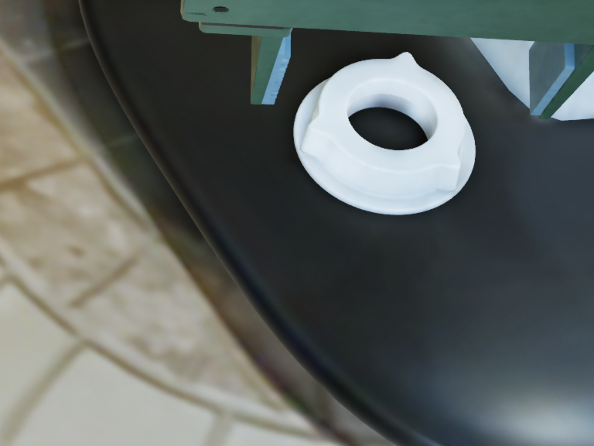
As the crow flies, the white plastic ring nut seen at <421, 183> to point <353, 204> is 1.0 inches.
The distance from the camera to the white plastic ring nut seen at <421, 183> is 27.7 inches.
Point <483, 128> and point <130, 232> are 5.3 inches apart.
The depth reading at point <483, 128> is 29.0 inches.
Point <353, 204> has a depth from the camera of 27.7 inches.
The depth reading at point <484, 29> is 21.6 inches.
